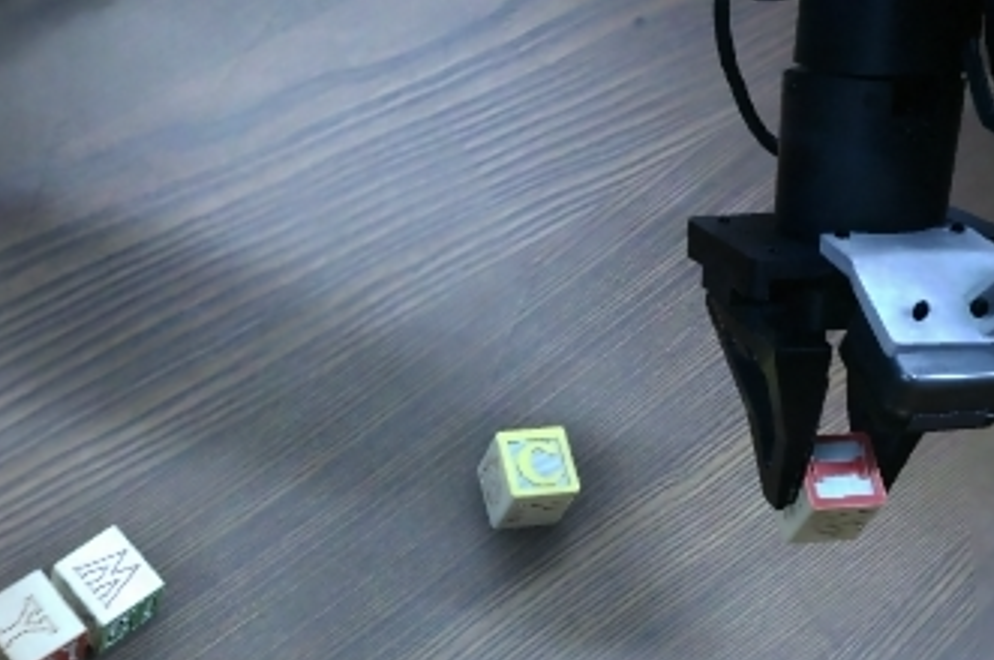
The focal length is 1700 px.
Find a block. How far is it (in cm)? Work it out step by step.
Location: (515, 460)
Opposite edges: (523, 429), (533, 524)
Size in pixels = sqrt((533 - 523)**2 + (524 - 429)**2) = 96 px
Physical size ~ 4.0 cm
Distance from the camera = focal length * physical size / size in pixels = 1700 * 4.0 / 96 = 70.8 cm
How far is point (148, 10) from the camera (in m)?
0.778
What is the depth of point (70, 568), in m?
0.626
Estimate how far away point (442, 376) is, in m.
0.725
